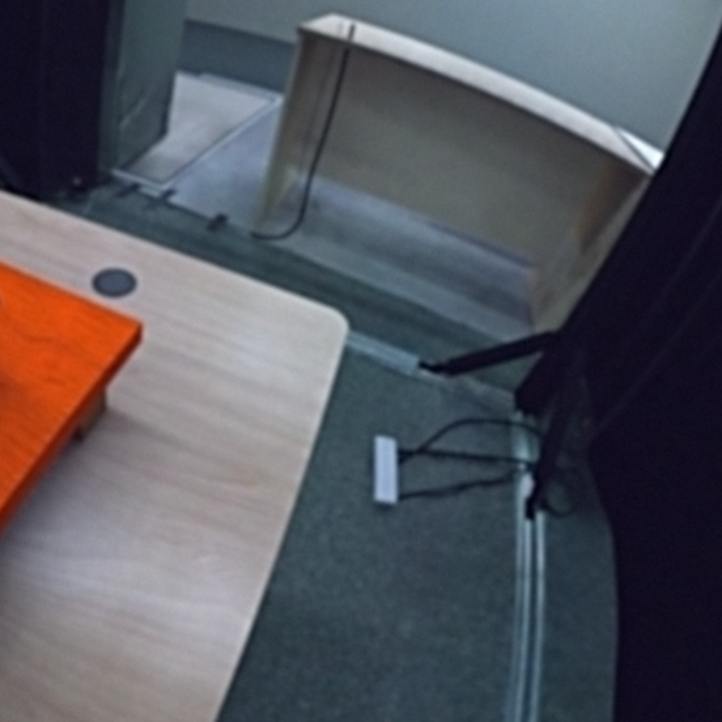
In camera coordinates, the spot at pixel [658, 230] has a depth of 110.0cm.
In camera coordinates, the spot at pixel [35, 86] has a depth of 123.5cm.
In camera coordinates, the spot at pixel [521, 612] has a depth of 107.5cm.
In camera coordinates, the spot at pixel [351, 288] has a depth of 174.5cm.
